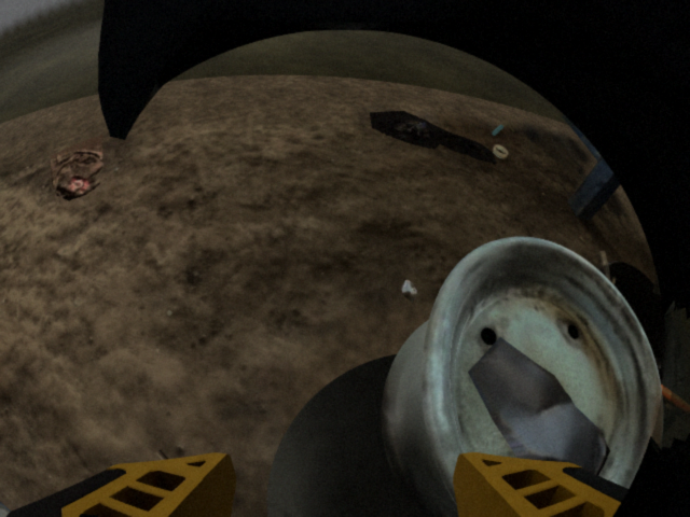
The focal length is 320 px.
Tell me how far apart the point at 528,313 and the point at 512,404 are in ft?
0.229

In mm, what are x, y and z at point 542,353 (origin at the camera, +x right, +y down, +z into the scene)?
(130, 63, 173)

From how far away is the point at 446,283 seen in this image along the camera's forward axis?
15.6 centimetres

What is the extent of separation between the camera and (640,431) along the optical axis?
0.407ft

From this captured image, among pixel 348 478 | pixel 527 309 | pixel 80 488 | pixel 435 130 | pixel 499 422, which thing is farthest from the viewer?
pixel 435 130

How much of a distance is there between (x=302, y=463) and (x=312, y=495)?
2.3 cm

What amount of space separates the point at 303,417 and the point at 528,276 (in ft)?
0.592

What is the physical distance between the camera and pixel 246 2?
13mm

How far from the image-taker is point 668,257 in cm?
1.0

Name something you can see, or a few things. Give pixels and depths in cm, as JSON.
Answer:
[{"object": "brown rag", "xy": [72, 172], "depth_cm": 54.9}]

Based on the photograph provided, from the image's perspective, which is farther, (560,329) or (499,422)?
(560,329)

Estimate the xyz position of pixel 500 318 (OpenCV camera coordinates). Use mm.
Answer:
(100, 39, 184)

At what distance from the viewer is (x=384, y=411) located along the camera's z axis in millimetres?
194

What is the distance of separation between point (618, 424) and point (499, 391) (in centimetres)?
11.6

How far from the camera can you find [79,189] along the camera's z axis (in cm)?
54.3

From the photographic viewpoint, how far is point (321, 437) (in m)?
0.184

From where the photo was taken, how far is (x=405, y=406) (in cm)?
17.2

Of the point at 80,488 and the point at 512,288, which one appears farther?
the point at 512,288
